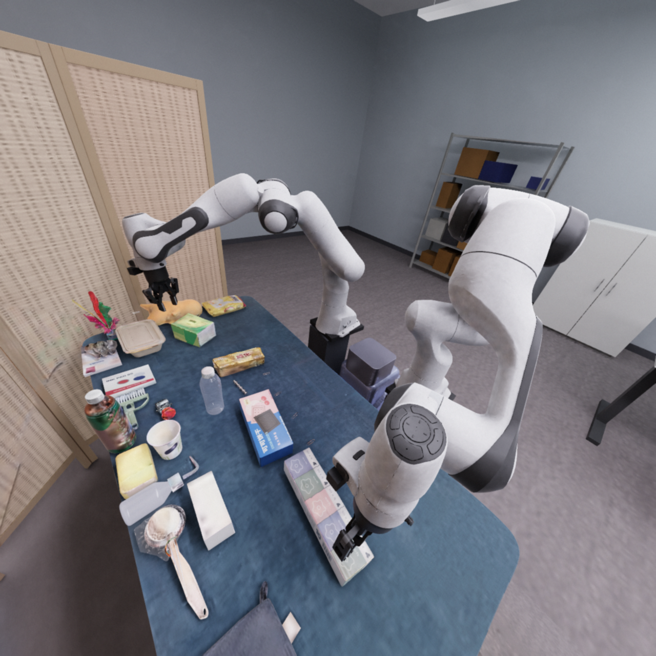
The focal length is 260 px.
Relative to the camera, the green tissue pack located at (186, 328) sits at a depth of 103.0 cm.
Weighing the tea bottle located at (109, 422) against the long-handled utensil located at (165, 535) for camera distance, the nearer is the long-handled utensil.
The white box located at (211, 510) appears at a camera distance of 56.7 cm.
